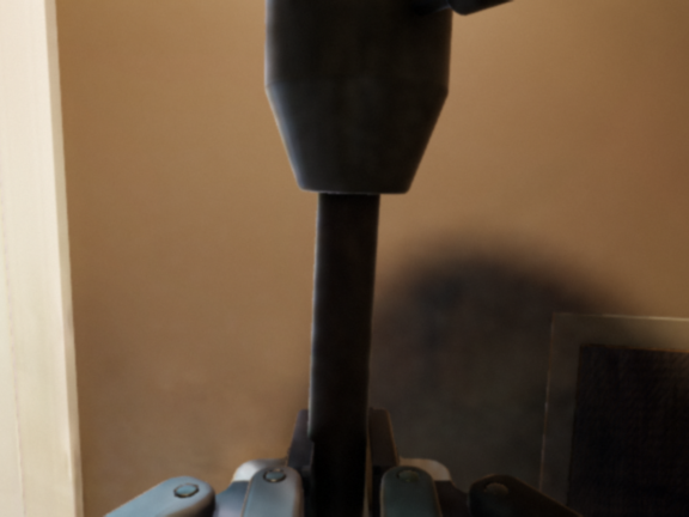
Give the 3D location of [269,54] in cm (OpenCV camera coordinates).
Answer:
(-1.7, -4.7, 12.3)

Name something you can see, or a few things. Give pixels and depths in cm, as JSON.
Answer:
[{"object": "floor lamp", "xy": [371, 85], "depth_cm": 11.3}]

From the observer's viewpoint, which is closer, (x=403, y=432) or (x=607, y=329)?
(x=607, y=329)

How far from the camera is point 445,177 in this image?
1.309 ft

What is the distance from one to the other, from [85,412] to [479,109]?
16.87 inches

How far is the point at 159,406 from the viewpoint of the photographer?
0.470 metres

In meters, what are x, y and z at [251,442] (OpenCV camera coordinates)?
(-0.080, 0.159, 0.459)

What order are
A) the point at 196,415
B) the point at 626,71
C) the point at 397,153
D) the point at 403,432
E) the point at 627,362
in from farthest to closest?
the point at 196,415, the point at 403,432, the point at 627,362, the point at 626,71, the point at 397,153

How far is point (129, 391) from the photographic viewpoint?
47.3 centimetres

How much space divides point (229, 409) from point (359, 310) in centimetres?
36.1

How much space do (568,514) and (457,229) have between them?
31.0cm

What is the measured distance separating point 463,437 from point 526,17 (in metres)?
0.320

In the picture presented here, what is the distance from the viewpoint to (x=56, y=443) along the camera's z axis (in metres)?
0.479

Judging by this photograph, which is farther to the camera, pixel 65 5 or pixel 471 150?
pixel 65 5

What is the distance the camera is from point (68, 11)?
434 mm

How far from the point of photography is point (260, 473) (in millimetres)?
120

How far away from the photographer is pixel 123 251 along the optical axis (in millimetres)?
455

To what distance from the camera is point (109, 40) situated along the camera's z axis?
43.1 cm
